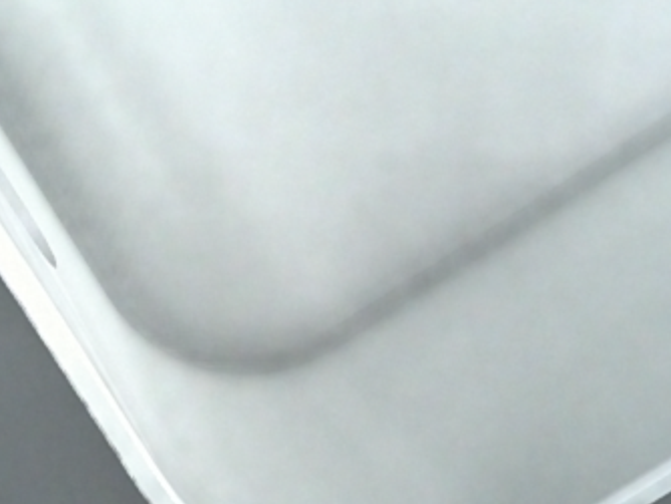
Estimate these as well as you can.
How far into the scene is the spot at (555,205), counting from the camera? In this image, the depth of the spot at (555,205) is roughly 26.6 cm.
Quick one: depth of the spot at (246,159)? The scene depth at the spot at (246,159) is 25.0 cm.
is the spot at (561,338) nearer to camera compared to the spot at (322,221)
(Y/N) Y
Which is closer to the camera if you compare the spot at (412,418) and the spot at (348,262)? Between the spot at (348,262) and the spot at (412,418), the nearer to the camera turns out to be the spot at (412,418).
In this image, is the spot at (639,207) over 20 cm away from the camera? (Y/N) Y
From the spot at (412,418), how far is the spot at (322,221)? The straight-line distance between the spot at (412,418) and the spot at (322,221) is 5.2 cm.
